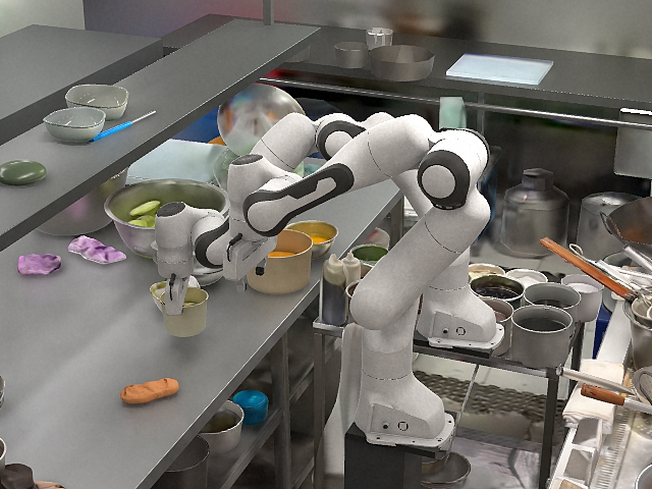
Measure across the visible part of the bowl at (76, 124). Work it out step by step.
Physical span: about 14.7 cm
Opposite edges: (44, 124), (103, 124)
Span in the image = 103 - 44 = 59 px
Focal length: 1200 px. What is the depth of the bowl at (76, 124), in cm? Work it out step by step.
Depth = focal length * physical span / span in the image = 1200 * 14.7 / 59 = 299.0 cm
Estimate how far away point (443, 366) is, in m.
4.671
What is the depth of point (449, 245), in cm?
239.9
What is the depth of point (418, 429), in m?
2.601
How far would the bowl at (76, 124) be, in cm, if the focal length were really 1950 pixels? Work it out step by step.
Depth = focal length * physical span / span in the image = 1950 * 14.7 / 59 = 485.8 cm
